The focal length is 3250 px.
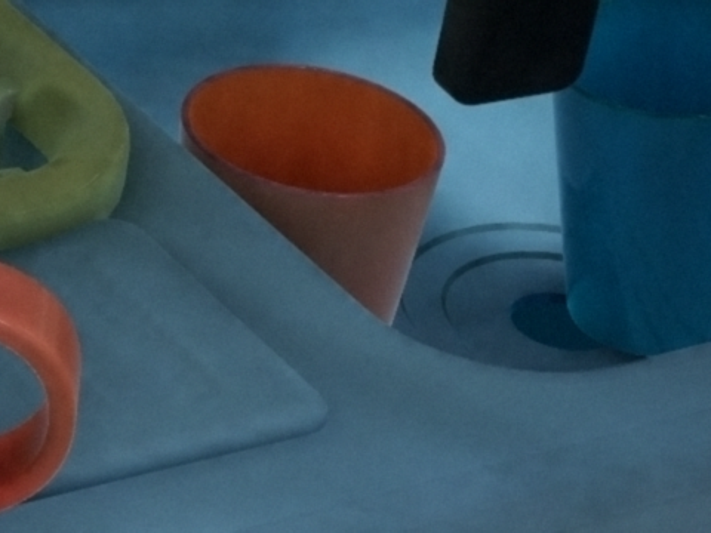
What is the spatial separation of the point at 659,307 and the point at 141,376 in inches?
6.27

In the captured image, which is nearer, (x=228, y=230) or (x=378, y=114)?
(x=228, y=230)

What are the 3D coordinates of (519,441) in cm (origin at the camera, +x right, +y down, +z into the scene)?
(2.1, 2.2, 41.5)

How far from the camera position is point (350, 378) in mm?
421

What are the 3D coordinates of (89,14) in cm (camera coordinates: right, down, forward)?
(-4.7, -4.5, 57.5)

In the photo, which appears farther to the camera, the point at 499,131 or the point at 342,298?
the point at 499,131

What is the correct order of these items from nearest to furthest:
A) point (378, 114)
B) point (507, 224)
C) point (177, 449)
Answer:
point (177, 449), point (378, 114), point (507, 224)

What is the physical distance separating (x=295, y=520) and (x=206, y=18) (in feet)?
0.70

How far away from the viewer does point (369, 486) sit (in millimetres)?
401

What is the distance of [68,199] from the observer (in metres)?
0.43

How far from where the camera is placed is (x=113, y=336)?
1.363ft

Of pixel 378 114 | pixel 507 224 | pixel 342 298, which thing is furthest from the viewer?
pixel 507 224

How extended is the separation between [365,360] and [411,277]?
0.14 meters

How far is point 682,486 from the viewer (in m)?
0.42

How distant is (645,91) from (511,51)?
0.12 meters

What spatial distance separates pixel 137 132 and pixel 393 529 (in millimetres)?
95

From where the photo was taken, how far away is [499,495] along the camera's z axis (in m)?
0.41

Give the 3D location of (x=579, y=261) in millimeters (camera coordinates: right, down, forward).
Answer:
(38, -1, 550)

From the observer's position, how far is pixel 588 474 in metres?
0.41

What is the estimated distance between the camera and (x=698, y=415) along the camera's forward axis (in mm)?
428

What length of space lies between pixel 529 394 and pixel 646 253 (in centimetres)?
11.9

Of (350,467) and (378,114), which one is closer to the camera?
(350,467)

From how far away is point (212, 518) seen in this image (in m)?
0.39
